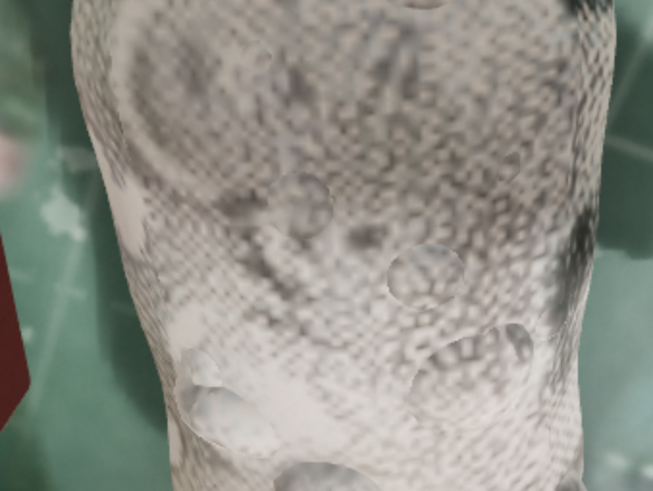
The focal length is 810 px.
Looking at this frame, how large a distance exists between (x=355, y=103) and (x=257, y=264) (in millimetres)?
14

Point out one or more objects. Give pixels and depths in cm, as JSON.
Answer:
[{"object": "whitish plaster figurine", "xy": [339, 164], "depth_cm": 5.4}]

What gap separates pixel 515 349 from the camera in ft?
0.205

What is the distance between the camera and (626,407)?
100 millimetres

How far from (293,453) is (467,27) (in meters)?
0.036

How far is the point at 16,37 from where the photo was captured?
8.4 cm

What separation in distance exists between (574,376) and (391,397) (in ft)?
0.076

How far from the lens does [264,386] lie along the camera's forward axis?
0.064 meters

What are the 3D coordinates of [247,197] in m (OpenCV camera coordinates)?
(-0.005, -0.003, 0.056)

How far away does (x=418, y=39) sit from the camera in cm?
5.1

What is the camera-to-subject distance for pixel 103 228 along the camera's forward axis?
91mm

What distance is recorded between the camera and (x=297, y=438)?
6.6cm

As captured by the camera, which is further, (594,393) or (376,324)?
(594,393)

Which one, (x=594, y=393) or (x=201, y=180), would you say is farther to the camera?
(x=594, y=393)

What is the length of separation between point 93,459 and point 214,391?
0.044 metres

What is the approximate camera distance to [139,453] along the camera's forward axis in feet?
0.337

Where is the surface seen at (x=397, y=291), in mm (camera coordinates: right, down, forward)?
(5, 3, 58)
